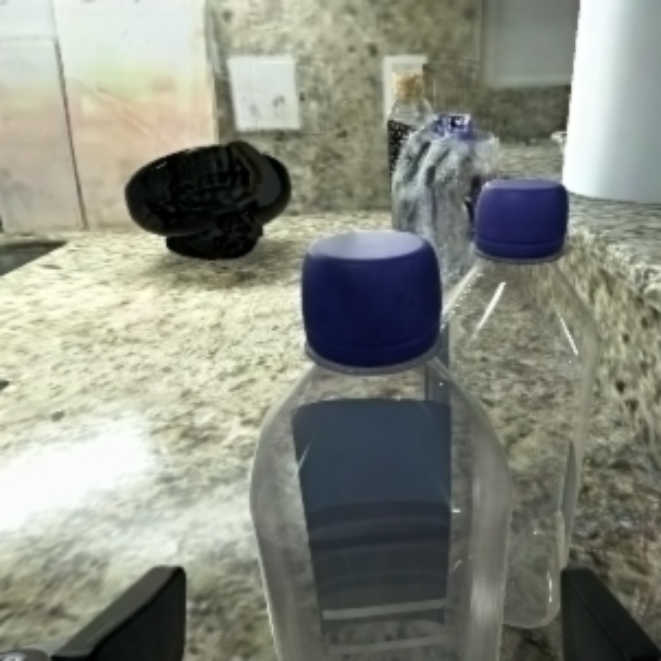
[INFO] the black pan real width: 8.2 inches.
